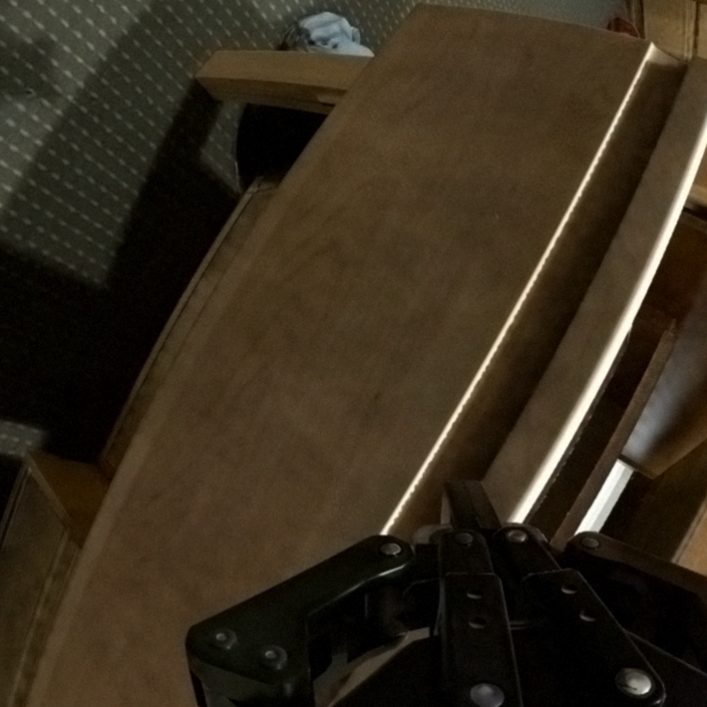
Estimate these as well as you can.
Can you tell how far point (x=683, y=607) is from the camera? 0.087 m
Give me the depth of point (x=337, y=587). 0.097 m
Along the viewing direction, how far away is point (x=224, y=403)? 0.255 m
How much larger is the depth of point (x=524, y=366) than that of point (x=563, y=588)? 0.116 m
